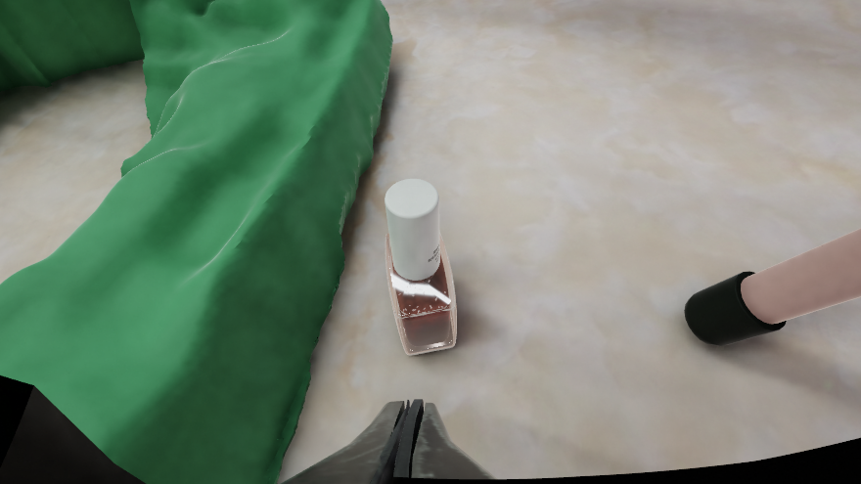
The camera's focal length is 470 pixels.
| the white nail polish cap seen at x=415, y=234 vertical displacement from end effector boresight, wrist camera | up 2 cm |
| in-plane offset from the tool axis to the pink music stand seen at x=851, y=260 | right 11 cm and up 2 cm |
| fingertip move to the point at x=197, y=125 | left 9 cm, up 3 cm and forward 10 cm |
| fingertip-to-small bottle distance | 4 cm |
| the white nail polish cap seen at x=415, y=234 forward separation from fingertips along the gripper's axis | 4 cm |
| distance camera to the pink music stand | 12 cm |
